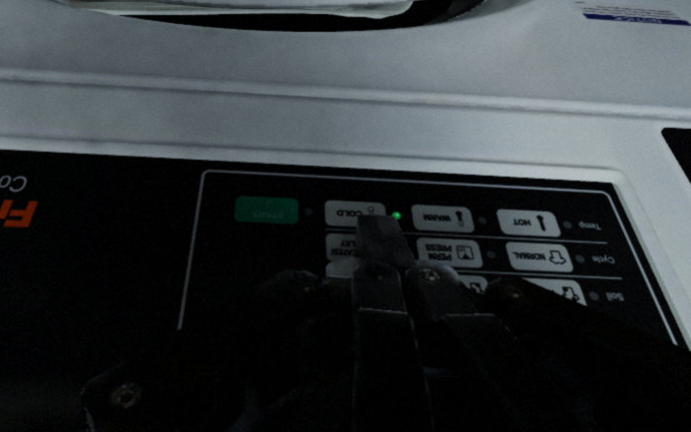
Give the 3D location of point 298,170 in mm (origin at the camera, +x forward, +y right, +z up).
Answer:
(210, -20, 19)

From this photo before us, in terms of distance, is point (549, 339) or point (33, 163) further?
point (33, 163)

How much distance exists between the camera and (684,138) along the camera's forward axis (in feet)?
0.83

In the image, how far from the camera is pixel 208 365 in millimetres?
94

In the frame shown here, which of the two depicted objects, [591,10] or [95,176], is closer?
[95,176]

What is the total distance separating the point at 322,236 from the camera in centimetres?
19.3

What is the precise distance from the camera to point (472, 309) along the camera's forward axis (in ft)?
0.39

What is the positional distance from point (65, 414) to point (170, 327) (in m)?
0.04

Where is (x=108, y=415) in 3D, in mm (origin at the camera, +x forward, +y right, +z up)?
(81, -37, -31)

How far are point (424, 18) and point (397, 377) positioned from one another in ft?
1.95

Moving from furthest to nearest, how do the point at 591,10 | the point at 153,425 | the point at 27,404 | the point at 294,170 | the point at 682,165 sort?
the point at 591,10 > the point at 682,165 > the point at 294,170 > the point at 27,404 > the point at 153,425

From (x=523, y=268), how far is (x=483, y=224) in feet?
0.07

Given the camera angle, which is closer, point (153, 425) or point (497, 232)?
point (153, 425)

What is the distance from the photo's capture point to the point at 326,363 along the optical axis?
0.12m

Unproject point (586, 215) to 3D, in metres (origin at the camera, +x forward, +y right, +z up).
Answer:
(0.218, 0.095, 0.001)

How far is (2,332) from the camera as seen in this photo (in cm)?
15.5

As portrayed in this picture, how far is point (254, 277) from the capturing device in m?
0.18

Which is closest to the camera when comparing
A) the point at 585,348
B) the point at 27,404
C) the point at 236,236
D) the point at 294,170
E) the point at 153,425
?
the point at 153,425

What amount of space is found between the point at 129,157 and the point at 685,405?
18.6cm

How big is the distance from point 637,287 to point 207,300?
154mm

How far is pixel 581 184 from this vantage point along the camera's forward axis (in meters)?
0.23

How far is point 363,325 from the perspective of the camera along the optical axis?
3.98 inches
